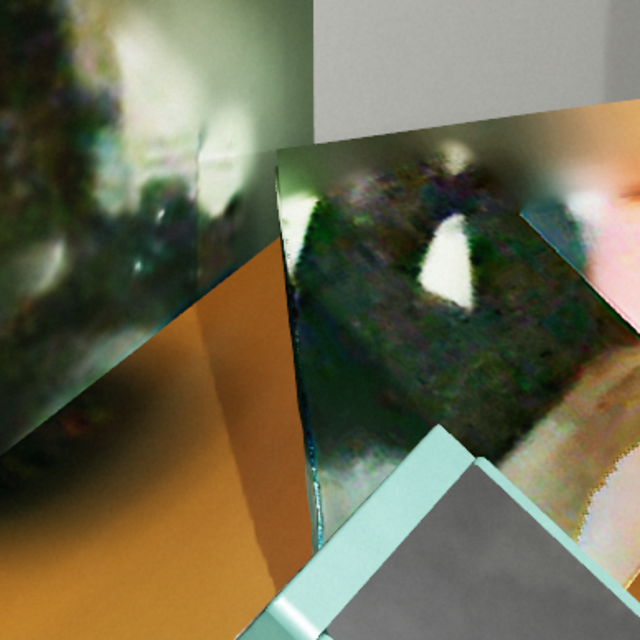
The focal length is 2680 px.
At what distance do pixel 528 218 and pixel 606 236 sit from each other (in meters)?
0.03

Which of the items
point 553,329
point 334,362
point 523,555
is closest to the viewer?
point 523,555

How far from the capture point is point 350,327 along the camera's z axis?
73.2cm

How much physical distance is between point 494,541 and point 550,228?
469 mm

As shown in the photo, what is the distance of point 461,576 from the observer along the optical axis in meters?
0.30

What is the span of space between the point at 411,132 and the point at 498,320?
60 millimetres

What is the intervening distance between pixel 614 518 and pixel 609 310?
0.06 meters

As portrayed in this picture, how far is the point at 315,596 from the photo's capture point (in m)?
0.28

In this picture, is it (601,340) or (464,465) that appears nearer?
(464,465)

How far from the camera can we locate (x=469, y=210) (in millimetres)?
757

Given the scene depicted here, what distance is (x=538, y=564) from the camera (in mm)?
306

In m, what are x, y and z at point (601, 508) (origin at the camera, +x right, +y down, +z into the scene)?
(0.082, 0.055, 0.786)

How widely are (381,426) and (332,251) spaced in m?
0.05

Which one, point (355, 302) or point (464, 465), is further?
point (355, 302)

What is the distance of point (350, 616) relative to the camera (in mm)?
283

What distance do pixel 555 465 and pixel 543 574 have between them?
0.47 metres

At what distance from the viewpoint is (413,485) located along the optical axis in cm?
30.3

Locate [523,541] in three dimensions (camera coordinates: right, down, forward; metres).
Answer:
(0.023, 0.025, 0.307)

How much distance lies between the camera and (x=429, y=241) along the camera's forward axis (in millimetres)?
753

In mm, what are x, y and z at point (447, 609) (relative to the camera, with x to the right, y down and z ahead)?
(14, 32, 293)

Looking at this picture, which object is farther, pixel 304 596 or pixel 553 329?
pixel 553 329

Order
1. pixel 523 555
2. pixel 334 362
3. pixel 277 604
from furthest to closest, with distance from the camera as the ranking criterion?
pixel 334 362
pixel 523 555
pixel 277 604

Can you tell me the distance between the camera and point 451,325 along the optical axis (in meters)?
0.75
